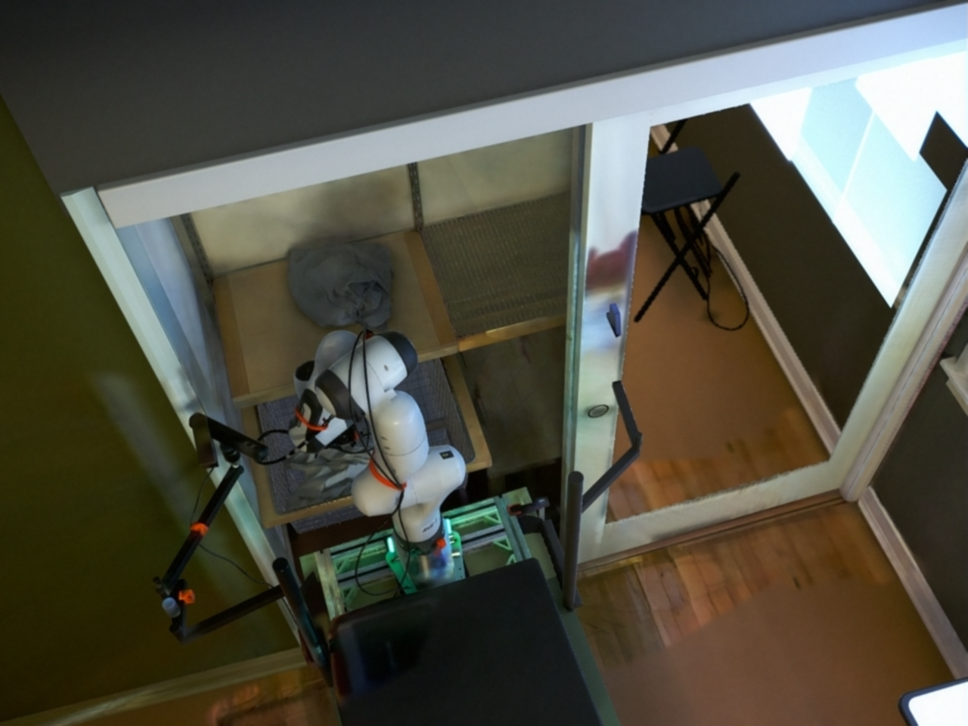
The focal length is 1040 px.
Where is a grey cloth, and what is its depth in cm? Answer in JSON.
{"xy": [361, 293], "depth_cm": 269.2}
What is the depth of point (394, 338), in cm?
205.5
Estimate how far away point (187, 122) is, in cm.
158.6
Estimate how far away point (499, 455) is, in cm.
314.0
